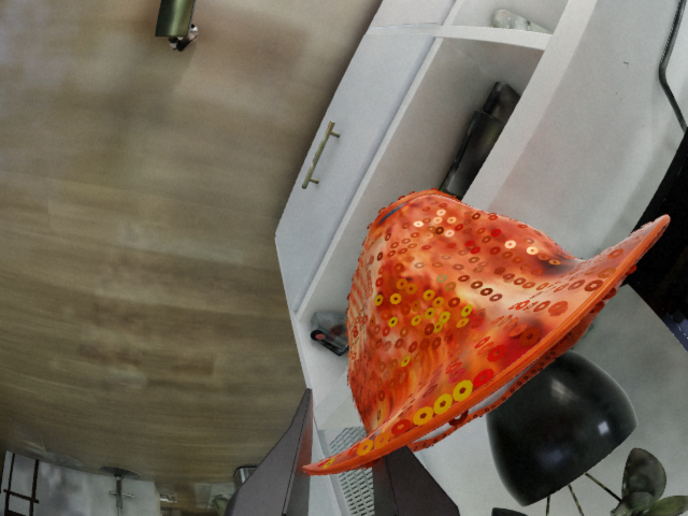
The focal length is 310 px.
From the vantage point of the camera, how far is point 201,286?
0.94 m

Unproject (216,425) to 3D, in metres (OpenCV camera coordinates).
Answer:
(-0.739, 0.970, 1.542)

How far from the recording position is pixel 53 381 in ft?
3.26

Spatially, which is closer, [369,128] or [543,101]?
[543,101]

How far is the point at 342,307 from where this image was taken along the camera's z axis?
0.57m

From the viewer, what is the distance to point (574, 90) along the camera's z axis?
187mm

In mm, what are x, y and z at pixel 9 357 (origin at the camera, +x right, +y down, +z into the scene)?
(-1608, 477, 827)

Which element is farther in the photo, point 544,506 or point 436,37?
point 544,506

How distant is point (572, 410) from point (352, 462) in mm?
385

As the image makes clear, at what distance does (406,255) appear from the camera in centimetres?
13.3

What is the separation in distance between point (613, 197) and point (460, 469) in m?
0.82

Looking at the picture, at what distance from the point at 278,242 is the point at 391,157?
15.56 inches

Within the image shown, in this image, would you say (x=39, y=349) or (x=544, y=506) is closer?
(x=544, y=506)

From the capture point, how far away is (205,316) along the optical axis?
102.4cm

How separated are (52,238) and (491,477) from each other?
4.724 ft

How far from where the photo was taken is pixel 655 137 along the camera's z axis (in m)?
0.25

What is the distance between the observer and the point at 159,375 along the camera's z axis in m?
1.15
